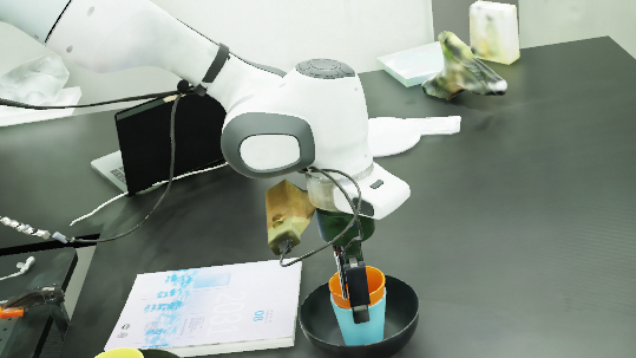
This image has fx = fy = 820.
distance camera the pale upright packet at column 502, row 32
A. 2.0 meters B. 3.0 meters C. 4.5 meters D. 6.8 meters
A

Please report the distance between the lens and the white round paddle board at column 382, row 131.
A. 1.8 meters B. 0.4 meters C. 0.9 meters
A

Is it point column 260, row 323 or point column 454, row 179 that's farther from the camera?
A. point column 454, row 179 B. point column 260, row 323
A

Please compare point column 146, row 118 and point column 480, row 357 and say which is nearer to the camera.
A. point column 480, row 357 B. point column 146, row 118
A

